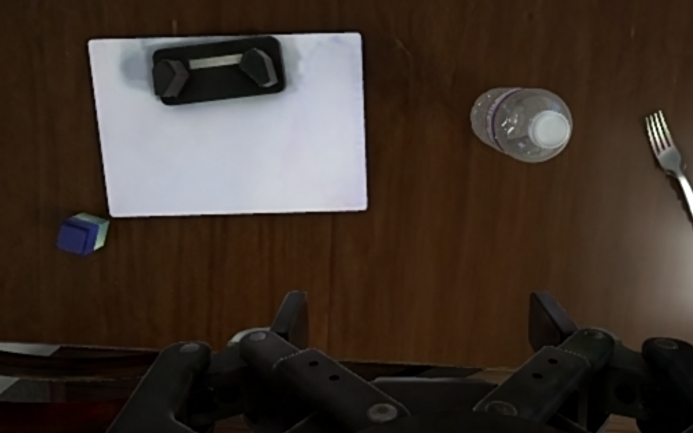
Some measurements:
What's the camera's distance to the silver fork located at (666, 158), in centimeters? Around 54.0 centimeters.
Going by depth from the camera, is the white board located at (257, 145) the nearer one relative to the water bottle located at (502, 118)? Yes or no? No.
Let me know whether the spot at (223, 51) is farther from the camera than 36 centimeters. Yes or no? Yes.
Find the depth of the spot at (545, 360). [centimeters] I'd estimate 12.6 centimeters.
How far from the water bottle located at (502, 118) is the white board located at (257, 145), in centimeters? The distance is about 28.8 centimeters.
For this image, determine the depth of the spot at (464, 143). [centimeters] It's roughly 56.2 centimeters from the lens.
